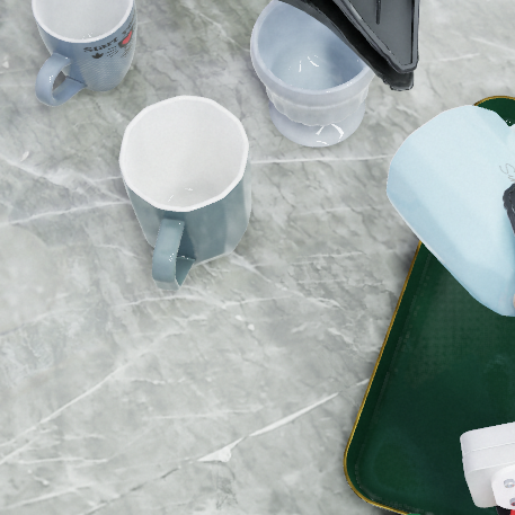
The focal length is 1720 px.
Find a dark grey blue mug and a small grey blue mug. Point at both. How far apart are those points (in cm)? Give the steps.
Dark grey blue mug: at (172, 145), depth ≈ 116.0 cm
Small grey blue mug: at (79, 1), depth ≈ 122.6 cm
Difference in the image plane ≈ 13.0 cm
Depth difference = 122.6 - 116.0 = 6.6 cm
Total distance = √(difference in the image plane² + depth difference²) = √(13.0² + 6.6²) = 14.6 cm
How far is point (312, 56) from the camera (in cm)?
123.7
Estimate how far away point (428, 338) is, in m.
1.17
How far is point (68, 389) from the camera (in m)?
1.14
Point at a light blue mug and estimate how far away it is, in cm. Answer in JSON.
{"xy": [432, 193], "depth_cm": 97.4}
